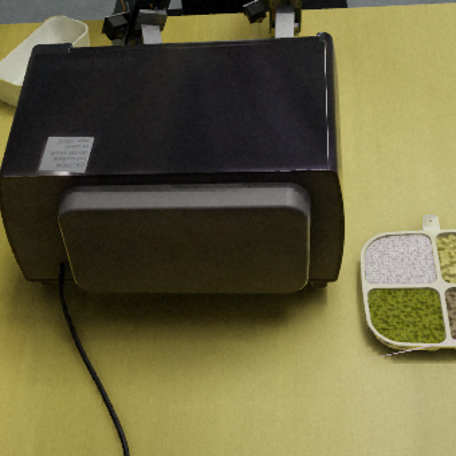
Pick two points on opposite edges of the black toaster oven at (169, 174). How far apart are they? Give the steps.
Actual span: about 28.4 cm
Opposite edges: (164, 43), (174, 292)
Span in pixels = sqrt((174 - 164)^2 + (292 - 43)^2) = 249 px
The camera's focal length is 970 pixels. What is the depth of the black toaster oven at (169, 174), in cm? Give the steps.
Distance from the camera = focal length * actual span / span in pixels = 970 * 28.4 / 249 = 110.6 cm
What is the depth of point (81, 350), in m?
1.096
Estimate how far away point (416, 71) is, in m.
1.328
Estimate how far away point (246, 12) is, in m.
1.326
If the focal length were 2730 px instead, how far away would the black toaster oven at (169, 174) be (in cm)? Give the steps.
Distance from the camera = focal length * actual span / span in pixels = 2730 * 28.4 / 249 = 311.4 cm
